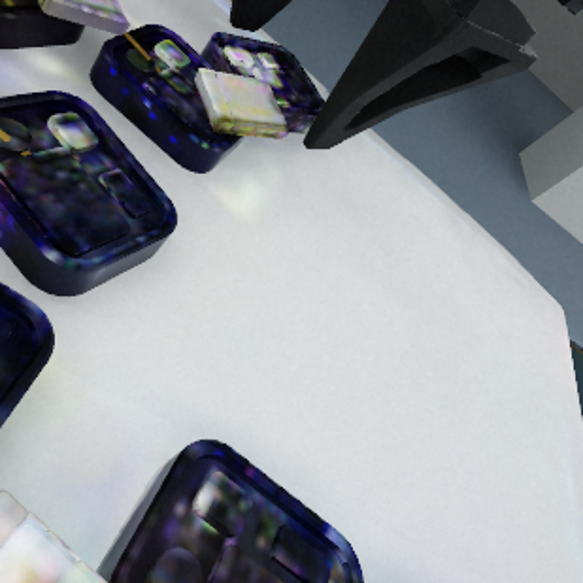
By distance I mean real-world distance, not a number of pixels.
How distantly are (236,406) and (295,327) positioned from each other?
3.6cm

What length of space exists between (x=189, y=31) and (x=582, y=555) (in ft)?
0.795

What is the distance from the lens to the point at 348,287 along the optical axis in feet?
0.625

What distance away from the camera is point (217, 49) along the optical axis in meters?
0.194

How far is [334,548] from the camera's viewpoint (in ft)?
0.393

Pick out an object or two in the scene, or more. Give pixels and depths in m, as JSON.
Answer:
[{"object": "dark electronic module", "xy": [251, 93], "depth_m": 0.180}]

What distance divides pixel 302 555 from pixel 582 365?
0.780 feet

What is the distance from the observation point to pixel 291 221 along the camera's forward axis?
0.623 feet

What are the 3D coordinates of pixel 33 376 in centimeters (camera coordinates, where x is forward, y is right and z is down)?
(9.7, -4.6, 1.5)

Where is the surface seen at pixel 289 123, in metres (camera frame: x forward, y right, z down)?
(0.210, -0.001, -0.067)

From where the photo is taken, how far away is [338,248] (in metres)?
0.199

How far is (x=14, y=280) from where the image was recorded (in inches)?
4.61

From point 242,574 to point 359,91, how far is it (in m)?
0.132

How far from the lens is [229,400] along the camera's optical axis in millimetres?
136

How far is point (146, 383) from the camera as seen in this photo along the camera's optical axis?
124 millimetres
